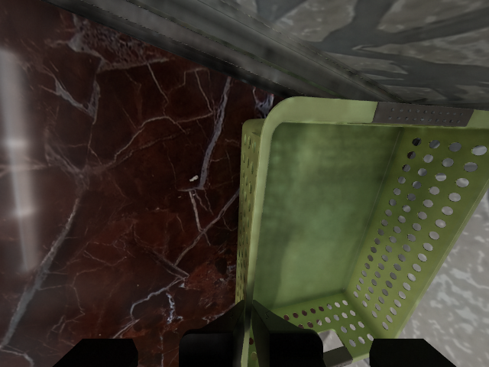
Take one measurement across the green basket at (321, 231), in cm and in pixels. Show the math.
Real span: about 21.4 cm
Opposite edges: (237, 230), (457, 239)
Span in pixels = sqrt((457 - 237)^2 + (239 - 230)^2) = 220 px
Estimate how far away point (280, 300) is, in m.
0.273
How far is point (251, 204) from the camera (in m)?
0.125
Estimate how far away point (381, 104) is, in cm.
9.6
